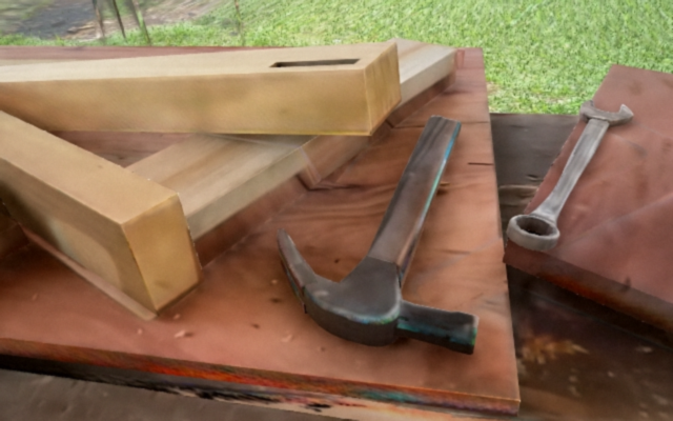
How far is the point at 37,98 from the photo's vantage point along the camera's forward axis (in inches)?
17.77

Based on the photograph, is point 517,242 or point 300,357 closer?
point 300,357

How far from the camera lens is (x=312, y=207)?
394 mm

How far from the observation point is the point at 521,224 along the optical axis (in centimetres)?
32.1

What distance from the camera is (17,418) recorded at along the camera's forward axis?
0.288 meters

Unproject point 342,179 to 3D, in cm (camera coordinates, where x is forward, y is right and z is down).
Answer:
(42.4, 0.5, -2.6)

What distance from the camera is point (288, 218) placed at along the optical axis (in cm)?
38.5

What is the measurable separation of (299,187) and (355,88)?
4.00 inches

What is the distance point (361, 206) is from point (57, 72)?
0.309 metres

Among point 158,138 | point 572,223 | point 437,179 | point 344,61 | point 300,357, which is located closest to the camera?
point 300,357

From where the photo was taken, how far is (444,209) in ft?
1.252

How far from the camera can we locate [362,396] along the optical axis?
0.277 metres

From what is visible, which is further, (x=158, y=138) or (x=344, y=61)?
(x=158, y=138)

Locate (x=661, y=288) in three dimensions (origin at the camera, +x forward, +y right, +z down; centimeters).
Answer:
(28.1, 18.3, 4.4)

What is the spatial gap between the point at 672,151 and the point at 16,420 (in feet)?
1.609

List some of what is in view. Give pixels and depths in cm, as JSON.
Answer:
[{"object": "silver combination wrench", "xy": [552, 208], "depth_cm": 33.0}, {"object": "light wood beam", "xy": [157, 261], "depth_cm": 29.6}]

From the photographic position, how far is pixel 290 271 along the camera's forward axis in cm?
30.4

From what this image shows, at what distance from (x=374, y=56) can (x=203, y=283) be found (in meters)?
0.194
